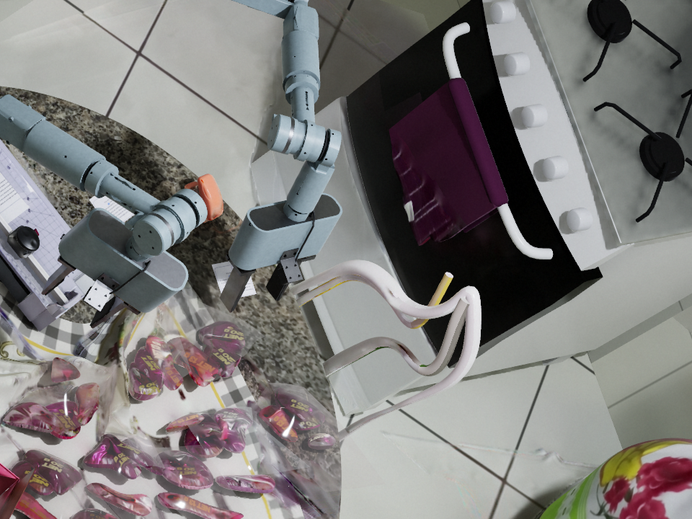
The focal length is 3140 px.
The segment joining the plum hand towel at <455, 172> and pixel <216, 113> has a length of 0.8 m.
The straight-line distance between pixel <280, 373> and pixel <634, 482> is 1.0 m.
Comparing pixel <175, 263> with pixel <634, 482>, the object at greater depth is pixel <634, 482>.
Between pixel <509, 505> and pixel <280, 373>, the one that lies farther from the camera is pixel <509, 505>.
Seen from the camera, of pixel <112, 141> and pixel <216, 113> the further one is pixel <216, 113>.
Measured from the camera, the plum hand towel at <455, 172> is 5.1 m away.
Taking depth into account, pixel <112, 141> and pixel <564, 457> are 1.6 m apart.
